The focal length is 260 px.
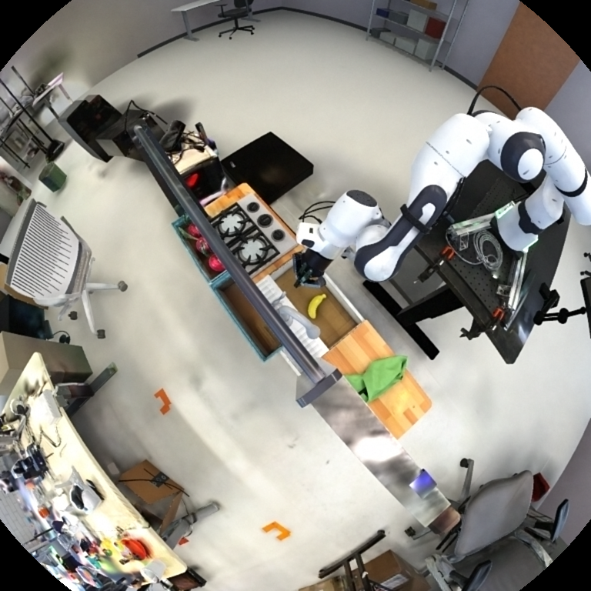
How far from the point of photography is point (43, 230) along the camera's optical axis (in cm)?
75.3

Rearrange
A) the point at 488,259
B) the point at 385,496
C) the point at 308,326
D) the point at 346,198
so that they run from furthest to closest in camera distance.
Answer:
the point at 385,496, the point at 488,259, the point at 308,326, the point at 346,198

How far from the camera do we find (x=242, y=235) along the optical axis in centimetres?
86.5

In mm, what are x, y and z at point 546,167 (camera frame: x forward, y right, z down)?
(325, 575, -293)

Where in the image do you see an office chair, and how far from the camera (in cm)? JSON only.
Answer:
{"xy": [479, 515], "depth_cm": 63.8}

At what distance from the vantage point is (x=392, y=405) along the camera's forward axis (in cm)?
74.5

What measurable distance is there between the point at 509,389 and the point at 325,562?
5.541ft

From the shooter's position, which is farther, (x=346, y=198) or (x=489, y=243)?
(x=489, y=243)

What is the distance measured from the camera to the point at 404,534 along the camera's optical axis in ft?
3.344

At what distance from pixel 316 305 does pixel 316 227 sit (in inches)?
13.50

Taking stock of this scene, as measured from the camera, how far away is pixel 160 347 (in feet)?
4.448

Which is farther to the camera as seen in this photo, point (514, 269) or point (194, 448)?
point (194, 448)

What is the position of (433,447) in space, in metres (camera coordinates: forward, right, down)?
(1.184, 0.826, 0.909)

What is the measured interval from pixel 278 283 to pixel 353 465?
1088 millimetres

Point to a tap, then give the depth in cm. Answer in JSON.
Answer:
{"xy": [298, 316], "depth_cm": 60.5}

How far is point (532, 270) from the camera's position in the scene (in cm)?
66.5

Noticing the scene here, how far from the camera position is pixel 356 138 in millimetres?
1760

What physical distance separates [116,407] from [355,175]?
7.420ft

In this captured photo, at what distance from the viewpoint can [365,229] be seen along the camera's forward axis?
0.559m
